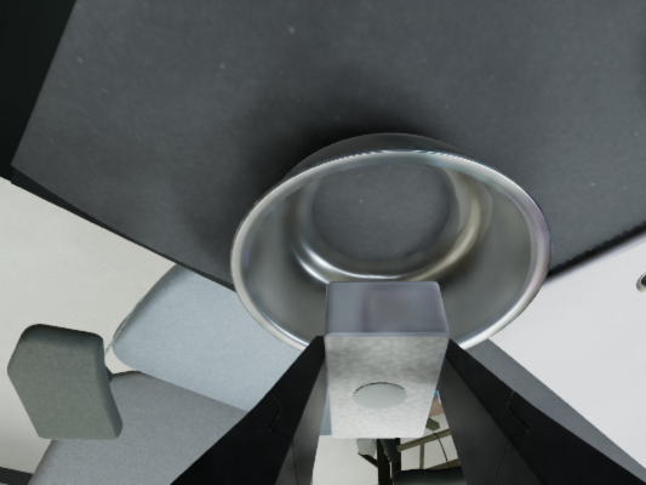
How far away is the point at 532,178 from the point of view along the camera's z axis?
0.617 feet

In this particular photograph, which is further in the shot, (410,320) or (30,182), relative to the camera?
(30,182)

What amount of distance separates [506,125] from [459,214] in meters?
0.046

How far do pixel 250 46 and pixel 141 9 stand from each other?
3.8 cm

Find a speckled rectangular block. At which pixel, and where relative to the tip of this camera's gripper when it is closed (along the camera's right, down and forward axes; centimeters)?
(375, 343), offset (-0.6, -0.5, -2.2)

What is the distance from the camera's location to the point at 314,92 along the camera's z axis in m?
0.166

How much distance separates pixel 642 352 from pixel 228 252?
276 mm

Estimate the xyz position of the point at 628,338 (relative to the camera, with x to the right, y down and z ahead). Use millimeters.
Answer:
(197, 62, 257)

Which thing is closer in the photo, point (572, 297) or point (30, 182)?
point (30, 182)

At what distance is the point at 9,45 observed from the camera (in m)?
0.163

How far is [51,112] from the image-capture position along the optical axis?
0.179 meters

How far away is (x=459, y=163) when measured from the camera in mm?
132

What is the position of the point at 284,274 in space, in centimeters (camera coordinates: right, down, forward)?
(-1.9, 1.6, 21.1)

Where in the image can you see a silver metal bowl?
(496, 238)

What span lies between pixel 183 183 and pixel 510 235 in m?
0.151

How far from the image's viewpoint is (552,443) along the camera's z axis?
8.3 centimetres

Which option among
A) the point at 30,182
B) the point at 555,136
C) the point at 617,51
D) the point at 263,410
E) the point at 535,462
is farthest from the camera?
the point at 30,182

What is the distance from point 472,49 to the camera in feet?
0.497

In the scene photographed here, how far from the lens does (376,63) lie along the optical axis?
0.157 m
